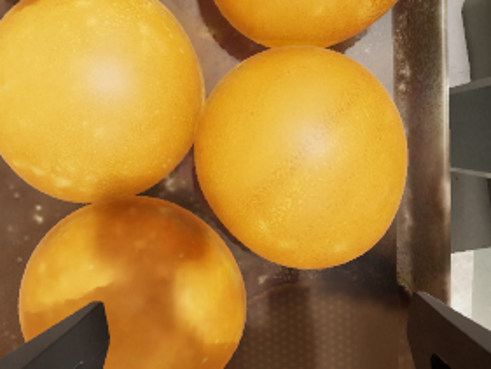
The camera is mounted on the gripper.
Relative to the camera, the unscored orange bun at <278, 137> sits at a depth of 15cm.
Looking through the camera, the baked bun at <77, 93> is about 16cm away.
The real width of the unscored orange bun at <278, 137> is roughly 9cm.
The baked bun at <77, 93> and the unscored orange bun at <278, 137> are 8cm apart.
